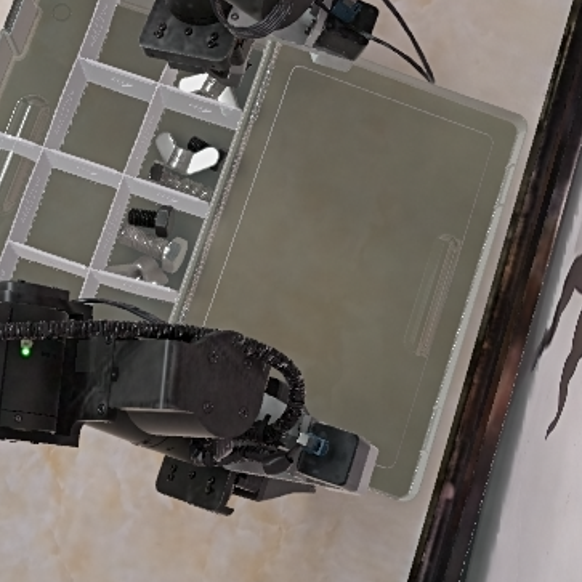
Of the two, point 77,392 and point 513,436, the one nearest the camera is point 77,392.
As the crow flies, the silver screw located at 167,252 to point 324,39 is 8.1 in.
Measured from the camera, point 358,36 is 33.2 in away.
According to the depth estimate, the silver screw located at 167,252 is 37.6 in from the camera.
